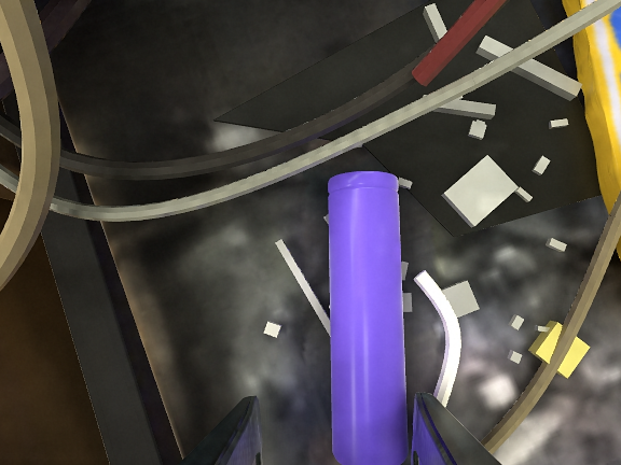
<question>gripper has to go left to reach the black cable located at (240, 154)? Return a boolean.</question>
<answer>True</answer>
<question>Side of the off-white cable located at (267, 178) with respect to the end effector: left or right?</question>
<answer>Left</answer>
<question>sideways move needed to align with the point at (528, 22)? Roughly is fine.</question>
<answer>Right: 2in</answer>
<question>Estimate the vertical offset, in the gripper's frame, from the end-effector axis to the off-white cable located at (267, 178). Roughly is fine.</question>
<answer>Up: 2in</answer>
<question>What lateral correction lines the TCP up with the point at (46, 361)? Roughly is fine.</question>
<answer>Left: 4in</answer>
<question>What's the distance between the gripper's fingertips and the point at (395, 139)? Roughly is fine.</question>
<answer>3in</answer>
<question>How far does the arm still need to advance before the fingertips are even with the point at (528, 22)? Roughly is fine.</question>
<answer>2in</answer>
